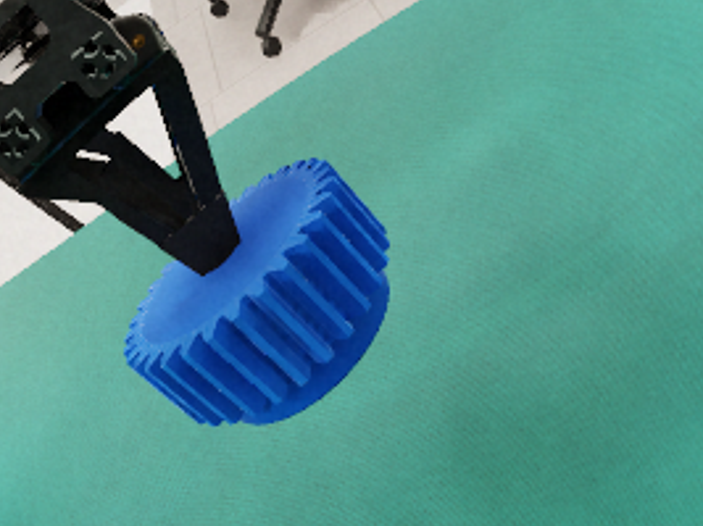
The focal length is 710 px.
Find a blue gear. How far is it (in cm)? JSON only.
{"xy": [293, 282], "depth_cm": 19.9}
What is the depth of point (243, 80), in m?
1.81
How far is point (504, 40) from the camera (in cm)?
40.4
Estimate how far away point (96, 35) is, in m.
0.16
